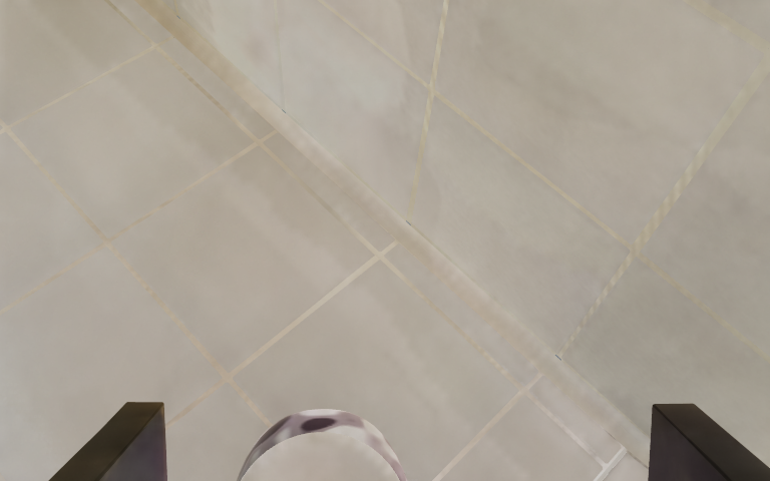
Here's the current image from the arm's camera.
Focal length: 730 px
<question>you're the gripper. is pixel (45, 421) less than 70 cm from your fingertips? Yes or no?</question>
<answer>yes</answer>
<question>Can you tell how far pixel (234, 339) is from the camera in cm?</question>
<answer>39.5</answer>
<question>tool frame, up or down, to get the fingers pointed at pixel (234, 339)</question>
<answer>down</answer>
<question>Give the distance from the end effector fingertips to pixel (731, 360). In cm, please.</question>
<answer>20.1</answer>
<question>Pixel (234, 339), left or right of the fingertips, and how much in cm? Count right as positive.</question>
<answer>-8.6</answer>
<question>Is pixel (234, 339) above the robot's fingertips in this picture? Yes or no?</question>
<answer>yes</answer>
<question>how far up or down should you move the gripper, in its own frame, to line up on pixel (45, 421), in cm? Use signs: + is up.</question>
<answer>-8.5</answer>
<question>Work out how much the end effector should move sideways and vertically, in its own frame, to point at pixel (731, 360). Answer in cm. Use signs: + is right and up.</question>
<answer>[13.4, -3.1]</answer>
